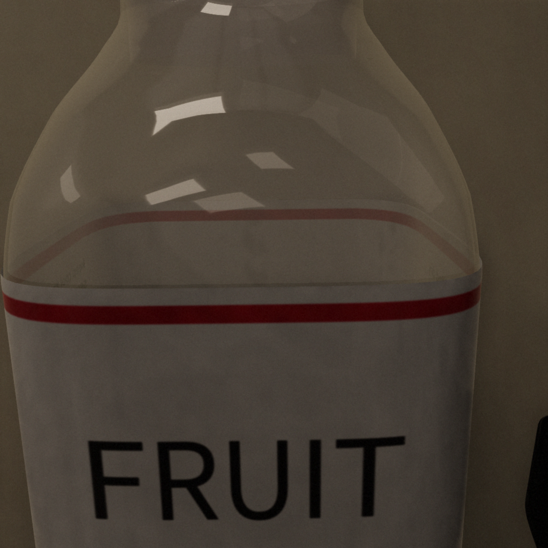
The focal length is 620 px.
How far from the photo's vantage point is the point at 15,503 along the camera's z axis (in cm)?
14.5

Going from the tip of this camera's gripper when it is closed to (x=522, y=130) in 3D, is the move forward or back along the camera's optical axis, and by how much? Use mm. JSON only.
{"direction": "forward", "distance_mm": 19}

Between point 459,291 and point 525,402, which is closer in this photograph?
point 459,291

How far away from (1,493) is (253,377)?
0.10 metres

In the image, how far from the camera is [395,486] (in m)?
0.07

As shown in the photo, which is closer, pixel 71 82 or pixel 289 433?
pixel 289 433

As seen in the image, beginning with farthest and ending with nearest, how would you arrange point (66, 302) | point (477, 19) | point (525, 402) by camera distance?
point (525, 402)
point (477, 19)
point (66, 302)

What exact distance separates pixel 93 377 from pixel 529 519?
78 millimetres

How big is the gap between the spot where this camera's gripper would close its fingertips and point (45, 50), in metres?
0.08

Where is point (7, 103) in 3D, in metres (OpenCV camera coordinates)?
(-0.051, -0.033, 0.120)

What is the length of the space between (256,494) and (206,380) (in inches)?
0.62

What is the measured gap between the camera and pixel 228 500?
74 millimetres

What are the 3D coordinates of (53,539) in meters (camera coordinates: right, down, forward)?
(-0.028, 0.033, 0.078)

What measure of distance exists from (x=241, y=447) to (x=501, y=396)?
0.280ft

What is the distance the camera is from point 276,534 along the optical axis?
7.5 centimetres

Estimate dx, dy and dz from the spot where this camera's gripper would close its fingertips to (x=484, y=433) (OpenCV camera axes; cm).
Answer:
(5.4, 0.4, 3.8)

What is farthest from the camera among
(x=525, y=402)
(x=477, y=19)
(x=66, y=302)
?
(x=525, y=402)

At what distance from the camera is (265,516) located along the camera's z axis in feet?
0.24

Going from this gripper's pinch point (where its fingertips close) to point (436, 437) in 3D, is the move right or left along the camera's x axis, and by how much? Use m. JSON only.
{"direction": "right", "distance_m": 0.026}

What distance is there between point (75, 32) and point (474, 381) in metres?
0.11

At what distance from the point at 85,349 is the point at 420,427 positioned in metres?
0.04

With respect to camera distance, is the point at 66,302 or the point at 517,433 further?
the point at 517,433

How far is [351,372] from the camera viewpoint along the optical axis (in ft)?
0.23

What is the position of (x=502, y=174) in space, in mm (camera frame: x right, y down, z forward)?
(46, -20, 124)

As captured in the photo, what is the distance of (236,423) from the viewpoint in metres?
0.07

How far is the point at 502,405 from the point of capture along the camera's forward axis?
0.14m

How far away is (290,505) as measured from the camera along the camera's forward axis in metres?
0.07
